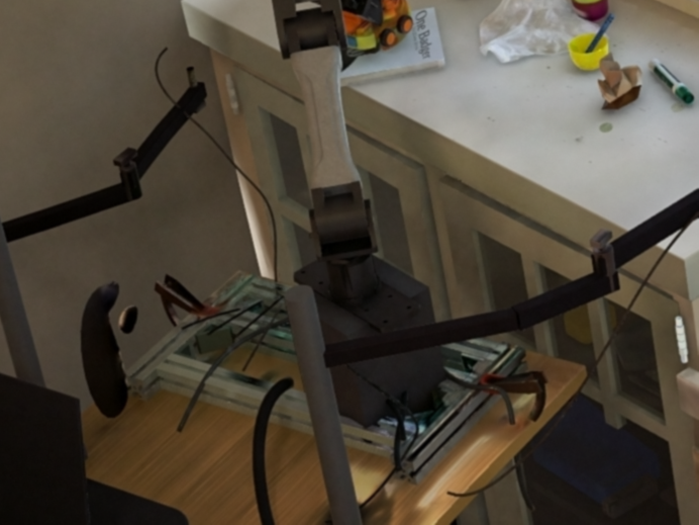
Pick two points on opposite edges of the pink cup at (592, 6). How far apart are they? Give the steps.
Physical size ≈ 5.1 cm
Opposite edges: (573, 9), (608, 5)
Size in the image = sqrt((608 - 573)^2 + (9 - 5)^2) = 35 px
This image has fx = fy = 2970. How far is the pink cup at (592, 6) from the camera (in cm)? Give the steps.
Distance from the camera = focal length * physical size / size in the image = 2970 * 5.1 / 35 = 432.8 cm
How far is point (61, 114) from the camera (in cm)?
466.1
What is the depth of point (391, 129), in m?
4.366
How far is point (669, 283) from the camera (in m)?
3.942
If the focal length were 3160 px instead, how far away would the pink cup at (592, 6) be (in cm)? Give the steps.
Distance from the camera = focal length * physical size / size in the image = 3160 * 5.1 / 35 = 460.5 cm
